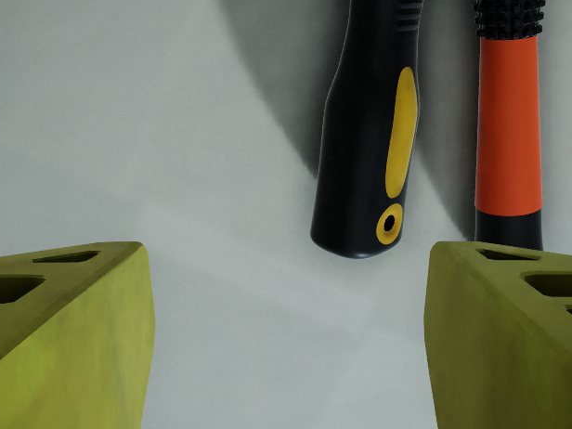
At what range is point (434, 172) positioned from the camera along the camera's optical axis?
6.19 inches

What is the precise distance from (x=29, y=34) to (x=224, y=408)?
0.289 ft

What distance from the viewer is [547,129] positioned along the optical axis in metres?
0.153

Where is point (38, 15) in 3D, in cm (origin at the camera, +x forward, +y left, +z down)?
(14.9, 4.5, -3.7)

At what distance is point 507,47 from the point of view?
0.444ft

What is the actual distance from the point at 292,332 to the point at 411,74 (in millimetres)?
62

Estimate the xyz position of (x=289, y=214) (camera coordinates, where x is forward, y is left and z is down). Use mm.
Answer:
(162, -1, 0)

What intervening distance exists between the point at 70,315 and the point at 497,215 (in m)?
0.096

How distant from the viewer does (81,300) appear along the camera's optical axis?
0.072 meters

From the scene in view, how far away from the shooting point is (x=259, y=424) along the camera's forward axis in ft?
0.591

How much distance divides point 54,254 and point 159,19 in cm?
7.4

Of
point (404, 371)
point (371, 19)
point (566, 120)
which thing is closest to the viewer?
point (371, 19)

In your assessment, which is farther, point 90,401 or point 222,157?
point 222,157

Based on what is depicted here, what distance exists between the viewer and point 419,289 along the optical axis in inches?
6.56

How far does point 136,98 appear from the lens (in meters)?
0.154

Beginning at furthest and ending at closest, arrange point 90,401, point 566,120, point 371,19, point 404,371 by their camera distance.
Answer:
point 404,371 > point 566,120 > point 371,19 > point 90,401

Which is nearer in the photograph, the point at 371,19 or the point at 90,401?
the point at 90,401

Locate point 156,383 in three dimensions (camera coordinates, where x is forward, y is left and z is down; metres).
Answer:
(0.177, 0.028, 0.037)

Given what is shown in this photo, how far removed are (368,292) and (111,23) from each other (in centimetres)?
7.3

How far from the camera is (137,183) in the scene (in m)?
0.160

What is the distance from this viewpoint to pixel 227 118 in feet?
0.507
